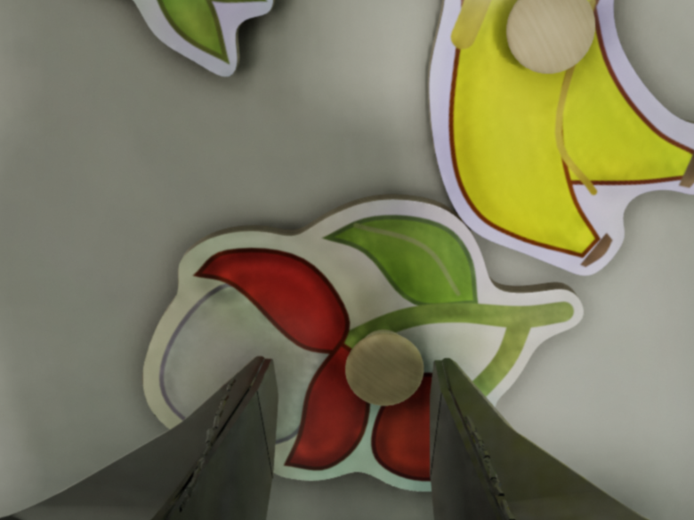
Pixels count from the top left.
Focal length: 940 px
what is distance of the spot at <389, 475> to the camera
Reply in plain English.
In camera coordinates, the spot at <389, 475> has a depth of 17.2 cm.
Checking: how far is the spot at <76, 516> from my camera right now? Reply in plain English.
The camera is separated from the spot at <76, 516> by 8.2 cm.
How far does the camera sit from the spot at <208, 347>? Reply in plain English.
Judging by eye, the spot at <208, 347> is 16.4 cm from the camera.
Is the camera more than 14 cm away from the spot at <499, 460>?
no
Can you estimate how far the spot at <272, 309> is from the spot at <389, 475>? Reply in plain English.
The actual distance between the spot at <389, 475> and the spot at <272, 309> is close to 3.8 cm.
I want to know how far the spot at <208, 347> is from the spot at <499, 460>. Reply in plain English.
The distance separating the spot at <208, 347> and the spot at <499, 460> is roughly 7.7 cm.
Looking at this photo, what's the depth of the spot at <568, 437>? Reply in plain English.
The z-distance from the camera to the spot at <568, 437> is 17.4 cm.
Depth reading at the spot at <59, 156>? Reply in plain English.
The spot at <59, 156> lies at roughly 15.8 cm from the camera.
